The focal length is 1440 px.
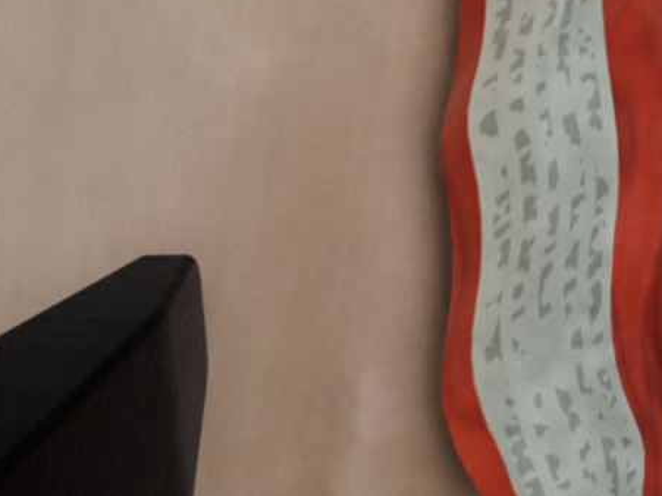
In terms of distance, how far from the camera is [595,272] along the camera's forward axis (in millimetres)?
130

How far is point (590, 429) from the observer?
0.442 ft

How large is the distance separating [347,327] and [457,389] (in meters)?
0.01

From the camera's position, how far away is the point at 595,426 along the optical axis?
0.13 meters

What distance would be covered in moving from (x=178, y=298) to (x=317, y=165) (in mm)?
56

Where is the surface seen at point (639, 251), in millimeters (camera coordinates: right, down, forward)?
(28, 0, 130)

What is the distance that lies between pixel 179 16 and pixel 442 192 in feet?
0.11

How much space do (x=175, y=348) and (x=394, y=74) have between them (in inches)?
2.47

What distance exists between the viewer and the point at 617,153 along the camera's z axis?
13.1cm

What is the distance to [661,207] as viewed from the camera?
0.13 meters

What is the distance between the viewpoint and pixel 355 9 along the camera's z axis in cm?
15.2

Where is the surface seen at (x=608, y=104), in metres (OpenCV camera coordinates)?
(0.025, -0.013, 0.131)

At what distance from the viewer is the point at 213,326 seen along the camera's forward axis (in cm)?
15.3

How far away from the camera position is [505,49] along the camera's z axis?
13.8 cm

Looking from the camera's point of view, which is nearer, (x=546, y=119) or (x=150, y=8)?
(x=546, y=119)
